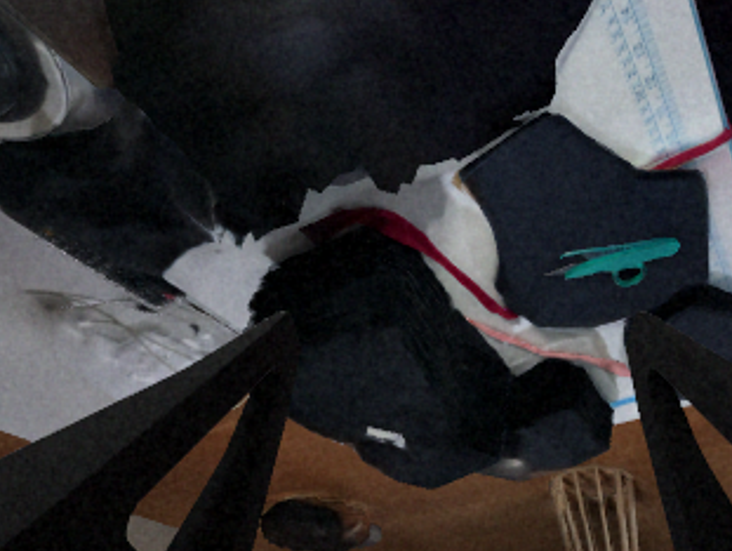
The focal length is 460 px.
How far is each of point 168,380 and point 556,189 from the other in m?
0.336

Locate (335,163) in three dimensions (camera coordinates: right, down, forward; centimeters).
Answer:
(-1.1, -6.7, 27.9)

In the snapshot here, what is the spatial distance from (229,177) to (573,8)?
8.95 inches

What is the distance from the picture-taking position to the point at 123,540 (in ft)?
0.238

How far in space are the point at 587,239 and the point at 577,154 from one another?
88 mm

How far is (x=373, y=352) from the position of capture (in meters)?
0.356

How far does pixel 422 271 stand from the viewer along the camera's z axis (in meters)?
0.432

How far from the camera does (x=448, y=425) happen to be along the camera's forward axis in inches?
16.59

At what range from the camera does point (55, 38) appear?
0.259 metres

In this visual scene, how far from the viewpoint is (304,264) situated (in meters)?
0.439

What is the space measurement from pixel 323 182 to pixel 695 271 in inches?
13.90

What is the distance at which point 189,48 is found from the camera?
0.690 ft

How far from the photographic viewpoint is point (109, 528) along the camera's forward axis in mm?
70

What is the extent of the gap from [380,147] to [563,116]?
144 mm

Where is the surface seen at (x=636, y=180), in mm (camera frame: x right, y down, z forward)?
(223, -79, 327)

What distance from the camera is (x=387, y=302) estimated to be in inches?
13.90

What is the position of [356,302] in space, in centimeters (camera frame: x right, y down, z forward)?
(0.1, 1.9, 35.8)
